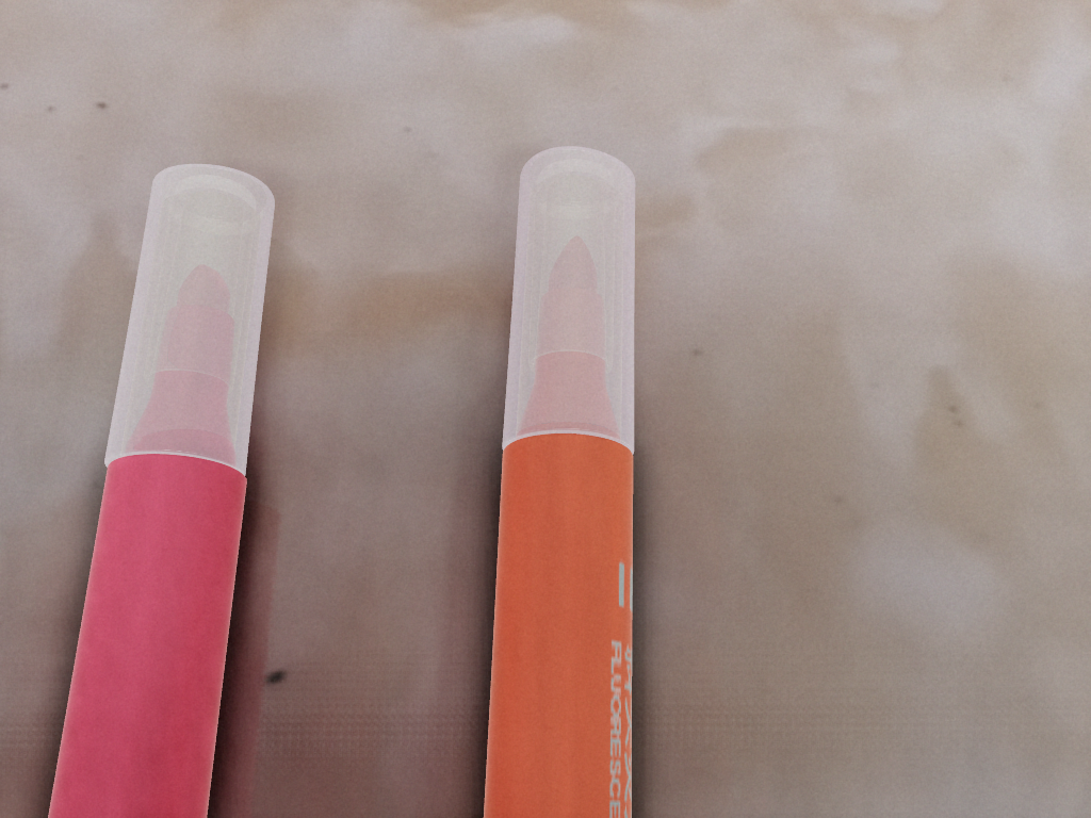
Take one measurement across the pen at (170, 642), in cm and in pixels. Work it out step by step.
Real size ≈ 1.4 cm
Edges: (79, 632), (226, 649)
Size in the image = √((226 − 79)² + (649 − 632)²) = 148 px
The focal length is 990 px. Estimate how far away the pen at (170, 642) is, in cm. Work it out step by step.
Distance from the camera = focal length × real size / size in the image = 990 × 1.4 / 148 = 9.4 cm
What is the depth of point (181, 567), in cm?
10.3
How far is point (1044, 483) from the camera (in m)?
0.12
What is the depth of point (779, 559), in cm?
11.8
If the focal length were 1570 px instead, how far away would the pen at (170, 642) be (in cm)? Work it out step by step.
Distance from the camera = focal length × real size / size in the image = 1570 × 1.4 / 148 = 14.9 cm
